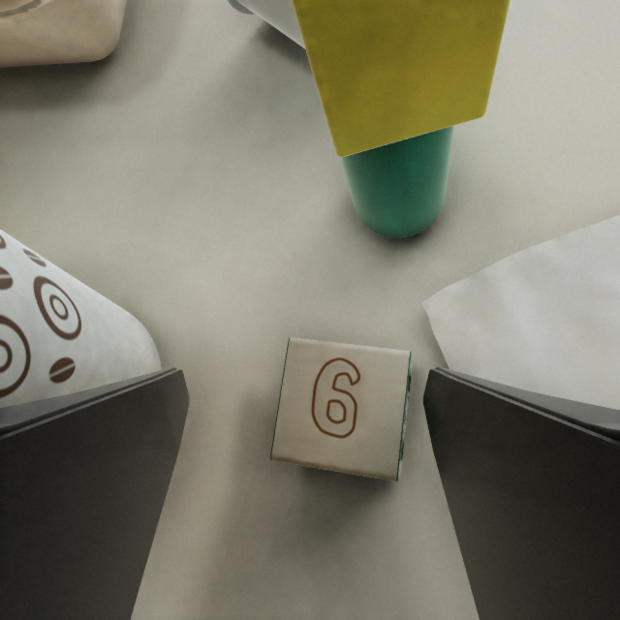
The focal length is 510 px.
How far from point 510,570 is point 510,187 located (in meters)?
0.115

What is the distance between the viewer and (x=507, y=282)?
147 millimetres

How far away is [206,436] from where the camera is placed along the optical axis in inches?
6.19

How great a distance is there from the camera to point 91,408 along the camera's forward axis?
0.070m

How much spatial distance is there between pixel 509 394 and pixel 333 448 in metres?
0.053

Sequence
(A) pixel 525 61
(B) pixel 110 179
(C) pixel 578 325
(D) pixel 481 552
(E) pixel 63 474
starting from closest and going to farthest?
(E) pixel 63 474, (D) pixel 481 552, (C) pixel 578 325, (A) pixel 525 61, (B) pixel 110 179

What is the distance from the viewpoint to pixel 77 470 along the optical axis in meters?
0.067

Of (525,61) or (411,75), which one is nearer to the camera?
(411,75)

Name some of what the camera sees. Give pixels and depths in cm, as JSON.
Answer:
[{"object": "number block", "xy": [364, 422], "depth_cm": 11.9}]

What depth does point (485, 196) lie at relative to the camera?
157 mm

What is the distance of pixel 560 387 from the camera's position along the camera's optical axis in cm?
13.9

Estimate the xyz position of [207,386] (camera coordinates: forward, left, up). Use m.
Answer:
(0.161, 0.032, -0.024)

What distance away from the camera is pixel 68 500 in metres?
0.065

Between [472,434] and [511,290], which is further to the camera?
[511,290]

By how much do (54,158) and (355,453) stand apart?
158 millimetres

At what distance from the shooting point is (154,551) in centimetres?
15.2

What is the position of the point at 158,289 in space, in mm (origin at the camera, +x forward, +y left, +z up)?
(172, 51, 7)

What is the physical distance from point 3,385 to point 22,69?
0.171m
